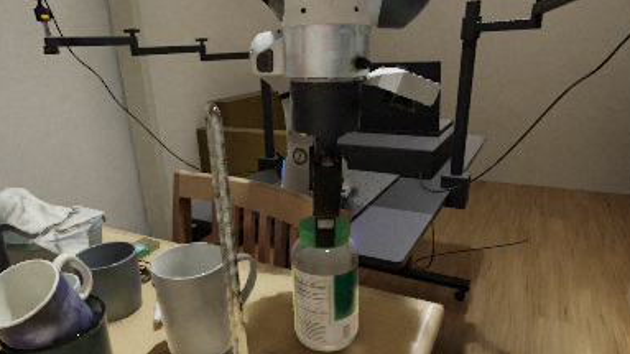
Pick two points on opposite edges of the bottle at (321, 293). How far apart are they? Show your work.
Real size ≈ 7.7 cm
Edge pixels: (292, 293), (358, 293)
Size in pixels = 358 − 292 = 66 px
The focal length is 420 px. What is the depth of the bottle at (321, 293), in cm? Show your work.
Distance = focal length × real size / size in pixels = 420 × 7.7 / 66 = 49.0 cm
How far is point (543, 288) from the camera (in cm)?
198.6
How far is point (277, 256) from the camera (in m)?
0.817
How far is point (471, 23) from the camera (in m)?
1.005
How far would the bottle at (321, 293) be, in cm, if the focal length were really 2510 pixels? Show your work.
Distance = focal length × real size / size in pixels = 2510 × 7.7 / 66 = 292.8 cm
